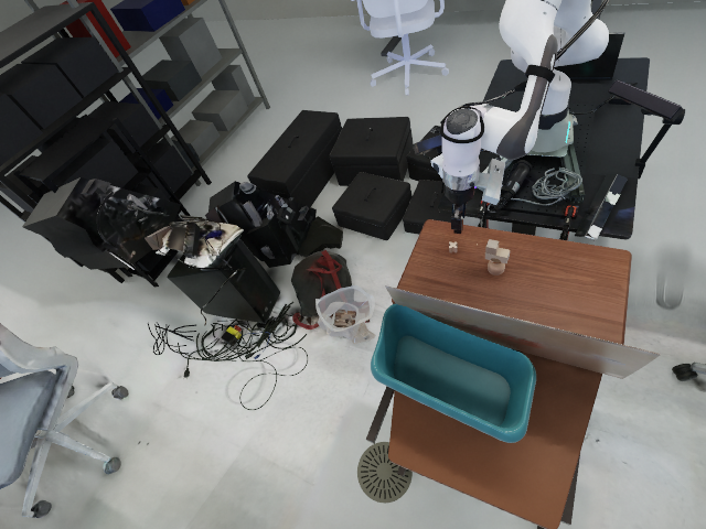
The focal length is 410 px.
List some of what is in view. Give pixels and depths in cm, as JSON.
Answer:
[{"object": "office chair", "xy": [32, 414], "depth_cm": 163.4}, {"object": "teal tub", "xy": [495, 379], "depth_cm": 114.9}, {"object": "cardboard backdrop", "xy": [619, 354], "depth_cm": 89.5}, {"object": "rucksack", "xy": [335, 273], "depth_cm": 213.7}]

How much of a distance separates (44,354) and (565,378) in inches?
75.60

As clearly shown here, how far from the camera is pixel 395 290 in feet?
3.50

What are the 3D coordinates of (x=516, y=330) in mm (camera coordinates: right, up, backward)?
(400, -160, -997)

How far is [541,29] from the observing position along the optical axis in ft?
2.78

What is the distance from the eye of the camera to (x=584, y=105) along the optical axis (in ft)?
5.25

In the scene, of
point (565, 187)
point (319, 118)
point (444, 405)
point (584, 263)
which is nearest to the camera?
point (444, 405)

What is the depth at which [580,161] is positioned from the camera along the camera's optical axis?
4.687 feet

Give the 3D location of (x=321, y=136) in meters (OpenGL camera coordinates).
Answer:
(-0.200, 0.818, -2.597)

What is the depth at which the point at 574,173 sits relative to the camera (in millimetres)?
1314

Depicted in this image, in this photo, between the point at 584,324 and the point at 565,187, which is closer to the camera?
the point at 584,324

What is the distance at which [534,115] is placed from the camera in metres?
0.89

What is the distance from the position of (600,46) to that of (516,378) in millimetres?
946

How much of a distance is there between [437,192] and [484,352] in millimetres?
1402

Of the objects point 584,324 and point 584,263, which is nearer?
point 584,324

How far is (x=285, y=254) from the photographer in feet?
6.92

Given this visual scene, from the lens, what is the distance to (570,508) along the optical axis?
0.95 m

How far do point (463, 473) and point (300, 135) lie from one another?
219.7cm
